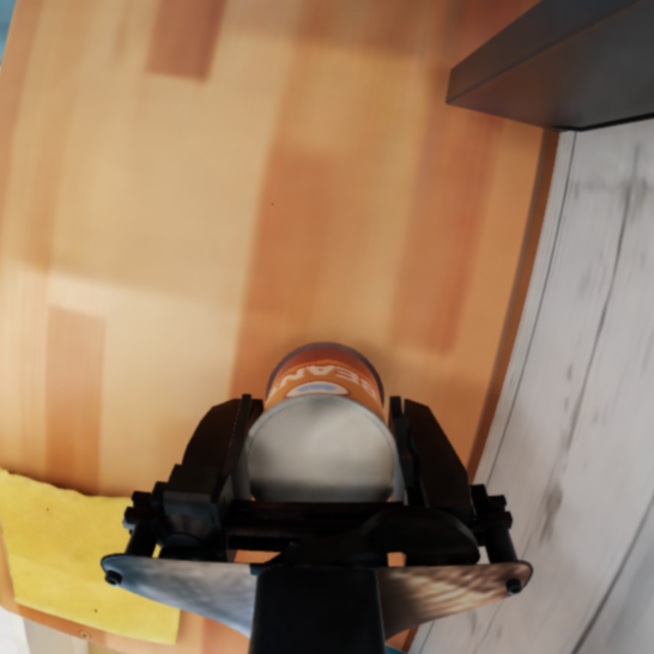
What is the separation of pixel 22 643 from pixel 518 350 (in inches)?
15.06

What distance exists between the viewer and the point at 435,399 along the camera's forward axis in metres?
0.234

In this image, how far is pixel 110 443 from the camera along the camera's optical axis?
0.245 m

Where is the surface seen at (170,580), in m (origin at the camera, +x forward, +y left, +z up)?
(0.116, 0.037, -0.061)

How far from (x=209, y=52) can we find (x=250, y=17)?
23 millimetres

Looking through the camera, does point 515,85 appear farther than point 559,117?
No

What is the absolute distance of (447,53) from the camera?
0.643ft

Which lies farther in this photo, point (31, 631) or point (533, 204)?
point (31, 631)

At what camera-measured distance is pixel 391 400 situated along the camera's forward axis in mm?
163

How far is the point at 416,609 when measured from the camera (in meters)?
0.118

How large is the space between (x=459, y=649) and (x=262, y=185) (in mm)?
219

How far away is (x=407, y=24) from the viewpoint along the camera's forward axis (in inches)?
7.61

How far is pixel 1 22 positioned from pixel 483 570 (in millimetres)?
572

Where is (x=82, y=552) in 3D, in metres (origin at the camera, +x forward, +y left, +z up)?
(0.256, 0.131, -0.125)

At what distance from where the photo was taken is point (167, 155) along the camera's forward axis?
0.209 m

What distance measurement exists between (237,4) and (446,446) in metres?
0.186

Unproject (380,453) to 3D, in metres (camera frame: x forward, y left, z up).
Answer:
(0.151, -0.015, -0.036)

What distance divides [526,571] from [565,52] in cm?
12.0

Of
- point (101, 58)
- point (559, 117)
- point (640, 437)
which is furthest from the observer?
point (101, 58)

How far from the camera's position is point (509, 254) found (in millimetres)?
217

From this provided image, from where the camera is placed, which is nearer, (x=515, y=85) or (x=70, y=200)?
(x=515, y=85)

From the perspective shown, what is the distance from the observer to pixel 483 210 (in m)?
0.213

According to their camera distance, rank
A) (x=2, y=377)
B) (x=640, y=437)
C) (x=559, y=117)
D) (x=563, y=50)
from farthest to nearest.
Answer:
(x=2, y=377) → (x=559, y=117) → (x=640, y=437) → (x=563, y=50)
